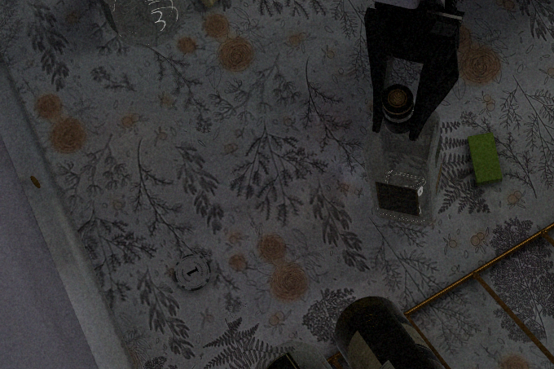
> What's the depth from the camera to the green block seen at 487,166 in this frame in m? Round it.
The depth is 2.1 metres.
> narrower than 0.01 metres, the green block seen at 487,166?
no
